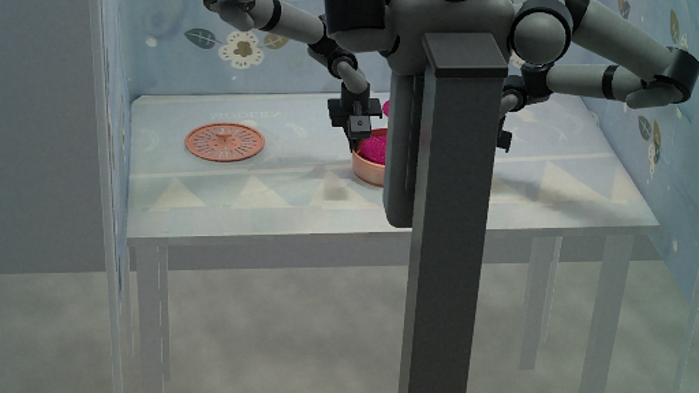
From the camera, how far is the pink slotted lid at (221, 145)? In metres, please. 2.60 metres
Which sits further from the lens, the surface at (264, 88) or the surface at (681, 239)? The surface at (264, 88)
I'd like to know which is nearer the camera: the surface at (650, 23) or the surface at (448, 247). The surface at (448, 247)
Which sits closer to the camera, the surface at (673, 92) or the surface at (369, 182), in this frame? The surface at (673, 92)
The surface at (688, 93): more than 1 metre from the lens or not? Yes
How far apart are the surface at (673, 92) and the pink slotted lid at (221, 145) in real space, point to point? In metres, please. 0.93 metres
